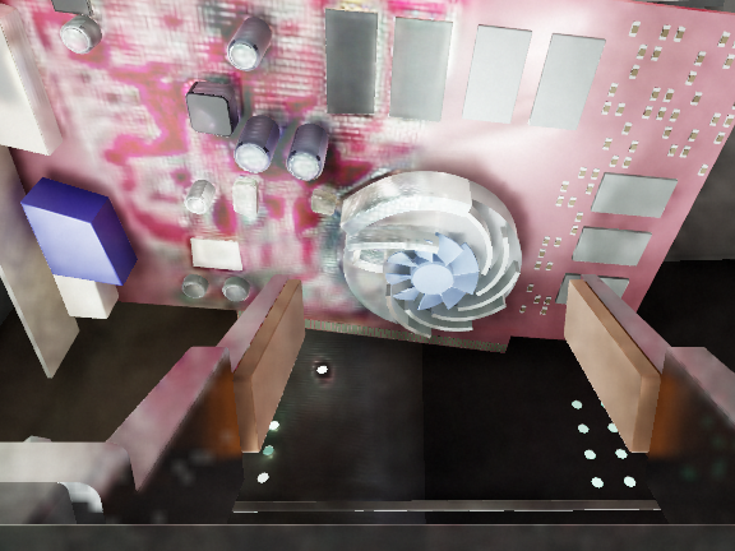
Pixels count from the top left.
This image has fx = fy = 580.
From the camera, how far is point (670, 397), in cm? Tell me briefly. Maybe 8.7 cm.
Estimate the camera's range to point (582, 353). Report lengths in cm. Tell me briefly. 12.3 cm from the camera.
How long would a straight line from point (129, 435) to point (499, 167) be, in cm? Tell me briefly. About 9.7 cm apart.
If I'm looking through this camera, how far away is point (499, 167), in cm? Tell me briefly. It's about 13.4 cm away.
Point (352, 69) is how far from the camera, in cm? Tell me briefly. I'd estimate 12.0 cm.
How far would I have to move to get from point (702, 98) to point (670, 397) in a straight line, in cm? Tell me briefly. About 7.1 cm, straight-line.
